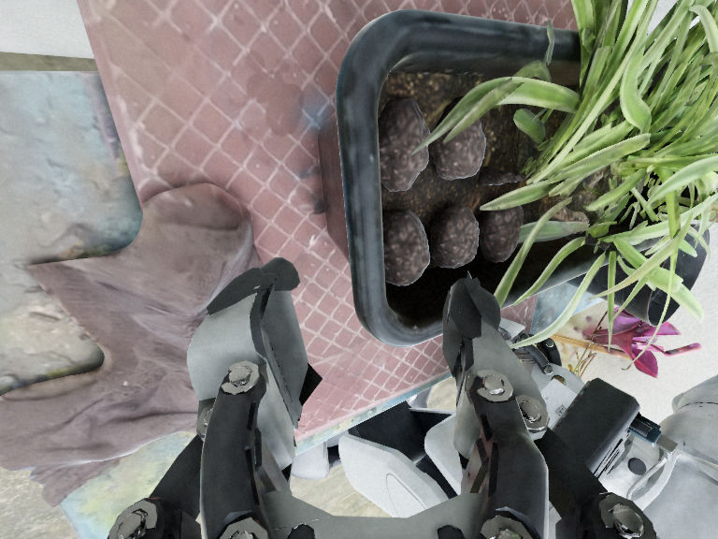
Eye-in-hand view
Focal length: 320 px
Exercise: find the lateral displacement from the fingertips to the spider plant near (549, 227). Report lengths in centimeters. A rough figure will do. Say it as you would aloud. Right by fifteen centimetres
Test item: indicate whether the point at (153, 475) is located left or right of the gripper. Left
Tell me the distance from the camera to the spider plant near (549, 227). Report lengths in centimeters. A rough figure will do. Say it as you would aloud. Twenty-six centimetres
